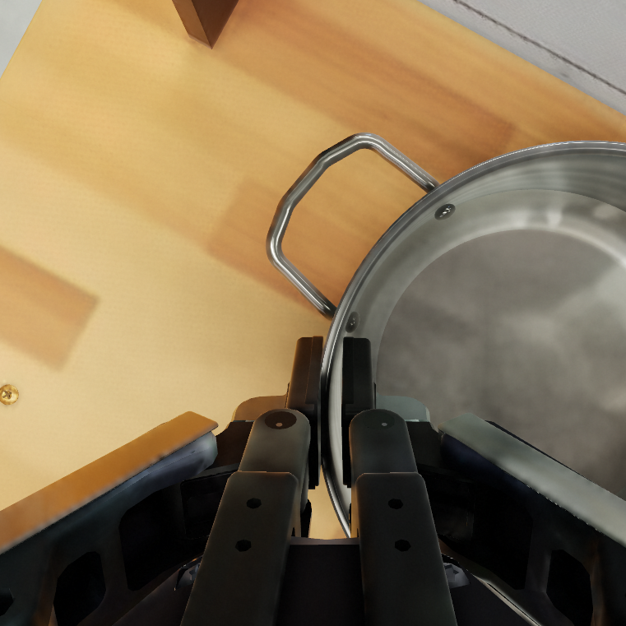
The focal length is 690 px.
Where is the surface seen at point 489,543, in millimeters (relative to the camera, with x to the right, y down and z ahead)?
(36, 46, 137)

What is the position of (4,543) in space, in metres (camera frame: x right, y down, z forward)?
(-0.047, 0.035, 0.109)

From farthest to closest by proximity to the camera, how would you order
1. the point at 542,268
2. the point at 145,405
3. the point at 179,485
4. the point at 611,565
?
the point at 145,405 > the point at 542,268 > the point at 179,485 > the point at 611,565

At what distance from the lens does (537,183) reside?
0.198 meters

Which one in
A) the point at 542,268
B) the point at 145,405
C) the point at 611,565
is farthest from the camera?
the point at 145,405

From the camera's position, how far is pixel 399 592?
0.308 feet

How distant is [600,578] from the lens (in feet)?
0.329

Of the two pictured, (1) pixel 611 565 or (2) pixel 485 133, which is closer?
(1) pixel 611 565

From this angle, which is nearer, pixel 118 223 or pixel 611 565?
pixel 611 565

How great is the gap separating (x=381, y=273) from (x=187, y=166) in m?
0.078

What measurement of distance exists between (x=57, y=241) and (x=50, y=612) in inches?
6.16

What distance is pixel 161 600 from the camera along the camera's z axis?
0.102m

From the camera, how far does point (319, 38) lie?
0.234 m

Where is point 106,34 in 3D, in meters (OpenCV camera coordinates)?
(-0.071, -0.096, 0.237)

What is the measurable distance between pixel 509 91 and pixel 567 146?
0.273 feet

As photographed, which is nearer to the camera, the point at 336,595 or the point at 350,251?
the point at 336,595

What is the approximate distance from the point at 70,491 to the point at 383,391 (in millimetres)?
123

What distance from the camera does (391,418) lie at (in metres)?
0.140

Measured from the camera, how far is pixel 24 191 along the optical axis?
9.43 inches

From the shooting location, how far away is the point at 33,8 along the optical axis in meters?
0.820

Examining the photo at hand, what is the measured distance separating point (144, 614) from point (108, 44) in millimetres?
198

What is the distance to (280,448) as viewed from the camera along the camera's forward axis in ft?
0.430
